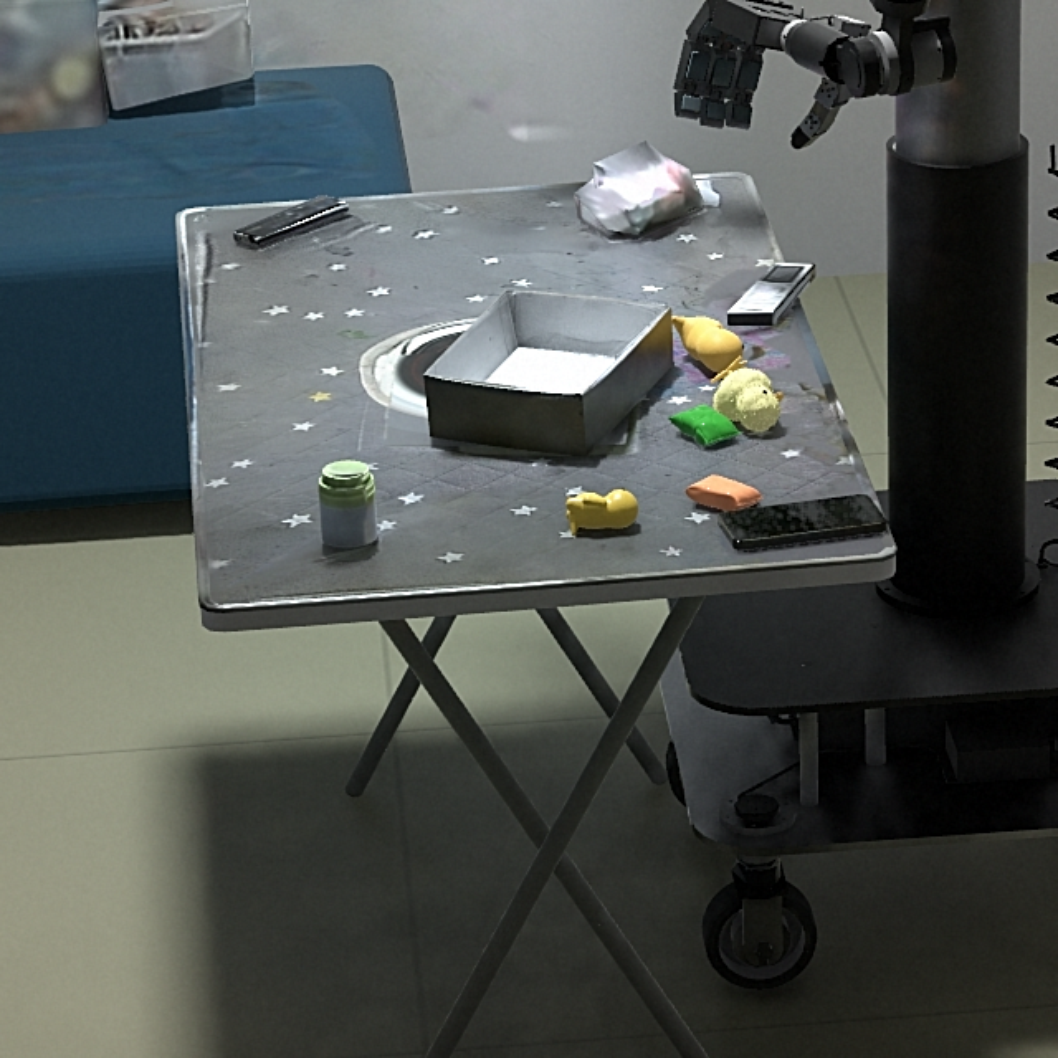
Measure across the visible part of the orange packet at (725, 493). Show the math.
Actual size ≈ 6.8 cm
Endpoints: (691, 484), (757, 502)
Size in pixels = √((757 − 691)² + (502 − 484)²) = 68 px
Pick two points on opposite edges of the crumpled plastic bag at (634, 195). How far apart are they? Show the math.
Actual size ≈ 10.7 cm
Endpoints: (616, 154), (651, 232)
Size in pixels = √((651 − 616)² + (232 − 154)²) = 85 px
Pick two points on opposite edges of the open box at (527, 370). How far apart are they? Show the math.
Actual size ≈ 24.5 cm
Endpoints: (436, 361), (656, 383)
Size in pixels = √((656 − 436)² + (383 − 361)²) = 221 px
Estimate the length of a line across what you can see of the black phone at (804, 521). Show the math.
Actual size ≈ 16.0 cm
Endpoints: (722, 532), (880, 512)
Size in pixels = √((880 − 722)² + (532 − 512)²) = 159 px
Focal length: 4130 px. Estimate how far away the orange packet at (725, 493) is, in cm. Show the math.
Distance = focal length × actual size / size in pixels = 4130 × 6.8 / 68 = 413.0 cm
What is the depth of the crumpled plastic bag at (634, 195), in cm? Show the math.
Distance = focal length × actual size / size in pixels = 4130 × 10.7 / 85 = 519.9 cm
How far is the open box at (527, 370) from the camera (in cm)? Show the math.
Distance = focal length × actual size / size in pixels = 4130 × 24.5 / 221 = 457.9 cm
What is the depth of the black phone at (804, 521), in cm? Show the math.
Distance = focal length × actual size / size in pixels = 4130 × 16.0 / 159 = 415.6 cm
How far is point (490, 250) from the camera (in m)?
4.86
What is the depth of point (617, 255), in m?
4.83
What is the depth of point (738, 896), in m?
4.63
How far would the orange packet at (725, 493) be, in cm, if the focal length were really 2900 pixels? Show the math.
Distance = focal length × actual size / size in pixels = 2900 × 6.8 / 68 = 290.0 cm
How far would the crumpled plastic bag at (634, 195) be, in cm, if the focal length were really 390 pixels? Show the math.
Distance = focal length × actual size / size in pixels = 390 × 10.7 / 85 = 49.1 cm
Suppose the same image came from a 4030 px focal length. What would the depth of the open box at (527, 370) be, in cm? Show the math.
Distance = focal length × actual size / size in pixels = 4030 × 24.5 / 221 = 446.8 cm
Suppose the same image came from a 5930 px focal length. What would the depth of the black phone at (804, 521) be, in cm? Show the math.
Distance = focal length × actual size / size in pixels = 5930 × 16.0 / 159 = 596.7 cm
